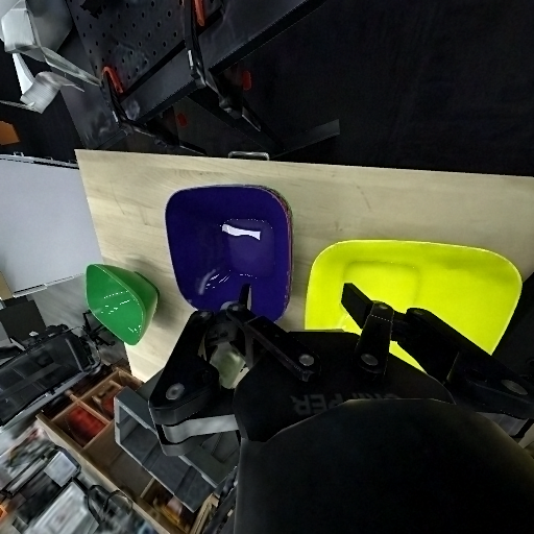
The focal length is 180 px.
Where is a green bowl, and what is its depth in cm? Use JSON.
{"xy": [116, 295], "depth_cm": 52.4}
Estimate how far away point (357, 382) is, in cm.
6.8
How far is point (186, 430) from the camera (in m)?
0.06
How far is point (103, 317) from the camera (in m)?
0.50
